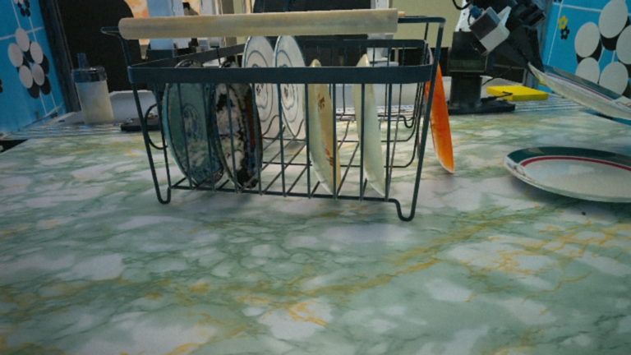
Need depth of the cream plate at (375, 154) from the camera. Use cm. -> 38.2 centimeters.
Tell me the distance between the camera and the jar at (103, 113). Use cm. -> 86.9 centimeters.
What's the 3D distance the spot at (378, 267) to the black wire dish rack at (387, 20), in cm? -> 20.0 centimeters.
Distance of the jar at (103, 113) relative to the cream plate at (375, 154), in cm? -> 70.8 centimeters.
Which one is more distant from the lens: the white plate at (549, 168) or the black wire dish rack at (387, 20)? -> The white plate.
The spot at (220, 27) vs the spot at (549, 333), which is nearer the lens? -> The spot at (549, 333).
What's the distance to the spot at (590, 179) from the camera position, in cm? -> 49.5 centimeters.
